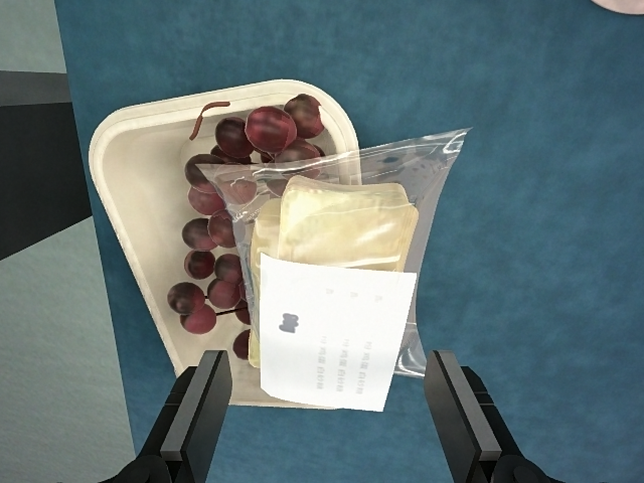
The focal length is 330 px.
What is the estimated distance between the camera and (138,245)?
0.169 meters

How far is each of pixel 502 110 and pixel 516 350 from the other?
170 millimetres

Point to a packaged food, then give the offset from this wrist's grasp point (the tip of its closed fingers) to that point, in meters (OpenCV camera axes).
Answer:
(344, 247), offset (0.005, -0.044, -0.015)

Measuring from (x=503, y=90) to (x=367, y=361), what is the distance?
15.2cm

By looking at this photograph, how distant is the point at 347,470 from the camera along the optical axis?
32.3 cm

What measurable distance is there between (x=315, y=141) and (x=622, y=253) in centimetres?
19.8

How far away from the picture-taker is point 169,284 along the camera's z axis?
0.622ft

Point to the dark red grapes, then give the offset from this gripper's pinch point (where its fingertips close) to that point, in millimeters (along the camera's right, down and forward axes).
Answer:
(268, 130), offset (-22, -86, -4)

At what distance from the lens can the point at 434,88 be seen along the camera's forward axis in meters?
0.171

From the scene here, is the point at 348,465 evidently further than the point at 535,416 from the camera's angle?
Yes

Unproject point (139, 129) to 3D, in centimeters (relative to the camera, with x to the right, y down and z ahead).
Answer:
(-7.9, -4.9, 14.1)

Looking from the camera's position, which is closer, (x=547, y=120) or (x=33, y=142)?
(x=547, y=120)

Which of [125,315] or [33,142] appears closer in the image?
[125,315]

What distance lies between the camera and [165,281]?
0.613 feet

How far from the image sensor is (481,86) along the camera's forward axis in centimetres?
16.8

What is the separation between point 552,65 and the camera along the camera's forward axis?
161 millimetres

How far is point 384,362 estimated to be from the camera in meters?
0.131

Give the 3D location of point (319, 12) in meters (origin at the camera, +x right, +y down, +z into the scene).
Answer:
(-0.001, -0.114, 0.162)

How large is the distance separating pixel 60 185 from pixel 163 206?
26.9 centimetres
